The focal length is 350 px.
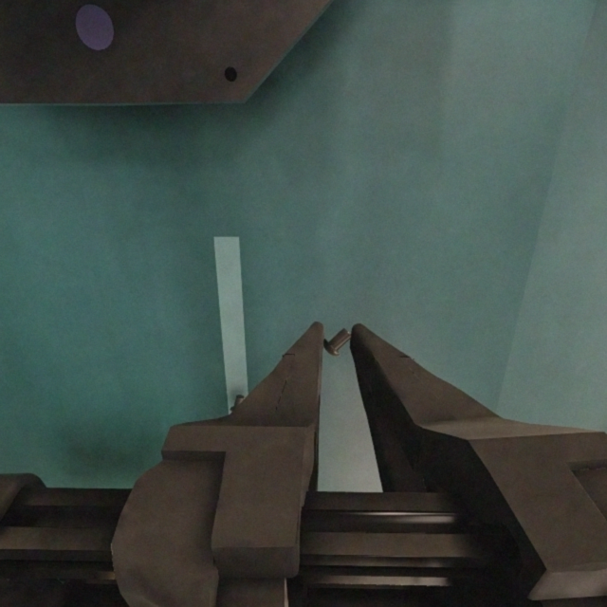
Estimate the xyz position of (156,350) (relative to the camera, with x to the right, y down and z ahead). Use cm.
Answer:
(-7.8, 2.5, 18.9)

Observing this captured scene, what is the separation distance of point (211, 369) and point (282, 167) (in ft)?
0.365

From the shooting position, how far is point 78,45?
4.18 inches

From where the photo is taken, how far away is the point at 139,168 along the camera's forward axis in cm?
15.6

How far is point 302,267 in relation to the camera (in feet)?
0.566

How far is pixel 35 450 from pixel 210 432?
8.78 inches

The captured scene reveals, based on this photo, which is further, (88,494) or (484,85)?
(484,85)

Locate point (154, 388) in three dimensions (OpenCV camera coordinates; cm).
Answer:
(-8.4, 4.8, 19.8)

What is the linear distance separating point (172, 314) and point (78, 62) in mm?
108

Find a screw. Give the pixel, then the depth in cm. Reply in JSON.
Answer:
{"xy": [338, 340], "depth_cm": 13.0}

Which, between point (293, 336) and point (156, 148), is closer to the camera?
point (156, 148)

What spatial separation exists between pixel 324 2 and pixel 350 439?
20.2 cm

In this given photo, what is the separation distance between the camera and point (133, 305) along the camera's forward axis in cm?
18.0

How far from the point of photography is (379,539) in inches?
2.18

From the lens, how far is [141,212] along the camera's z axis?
0.534 ft

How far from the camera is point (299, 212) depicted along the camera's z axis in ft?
0.534

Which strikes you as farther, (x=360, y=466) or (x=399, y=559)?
(x=360, y=466)

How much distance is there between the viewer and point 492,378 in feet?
0.642
